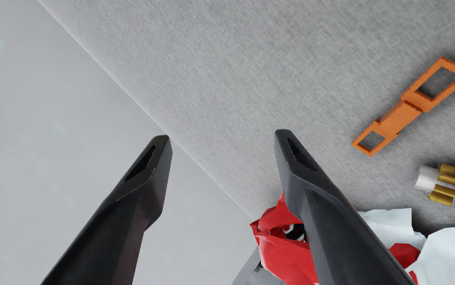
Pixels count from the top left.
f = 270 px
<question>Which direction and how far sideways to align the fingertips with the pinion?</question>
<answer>right by 11.7 centimeters</answer>
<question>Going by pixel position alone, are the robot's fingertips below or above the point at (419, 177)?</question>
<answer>above</answer>
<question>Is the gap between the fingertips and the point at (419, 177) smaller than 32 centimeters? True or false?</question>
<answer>true</answer>
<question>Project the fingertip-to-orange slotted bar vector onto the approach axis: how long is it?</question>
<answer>4.3 centimeters</answer>
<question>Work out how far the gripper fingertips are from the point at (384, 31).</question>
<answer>10.1 centimeters</answer>
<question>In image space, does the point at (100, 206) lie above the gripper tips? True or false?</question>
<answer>false</answer>
